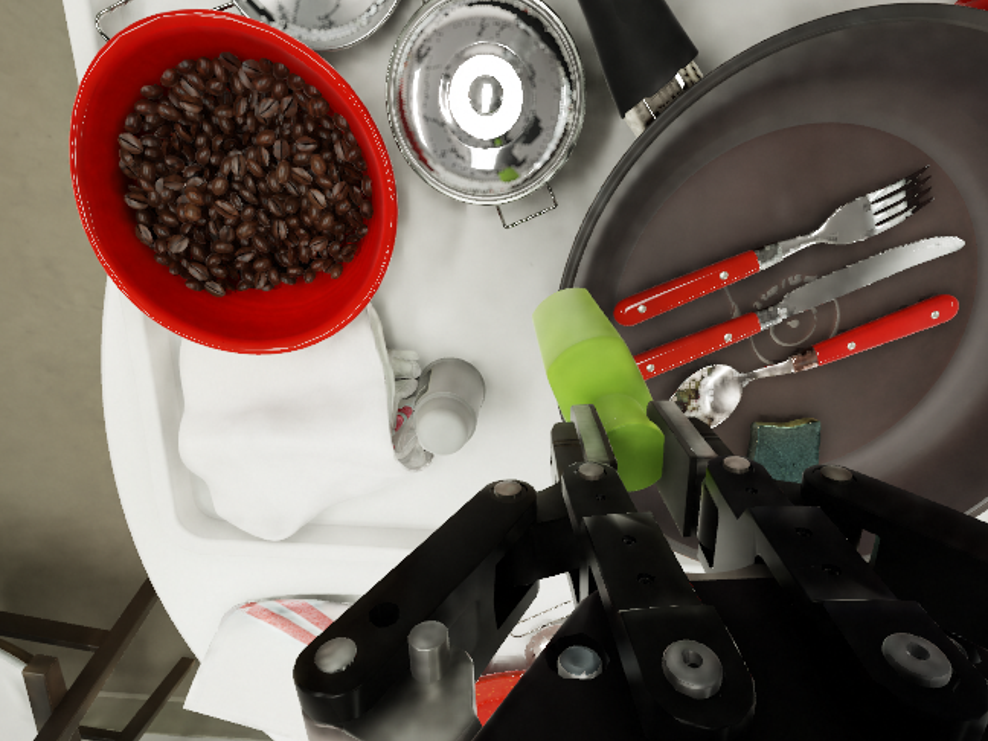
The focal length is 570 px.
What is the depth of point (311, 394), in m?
0.34
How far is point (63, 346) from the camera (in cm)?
113.9
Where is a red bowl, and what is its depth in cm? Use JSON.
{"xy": [124, 67], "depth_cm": 26.8}
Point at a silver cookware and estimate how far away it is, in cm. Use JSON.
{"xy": [499, 122], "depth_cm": 27.4}
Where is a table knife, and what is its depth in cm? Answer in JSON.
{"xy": [825, 287], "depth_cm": 34.5}
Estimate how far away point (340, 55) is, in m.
0.31
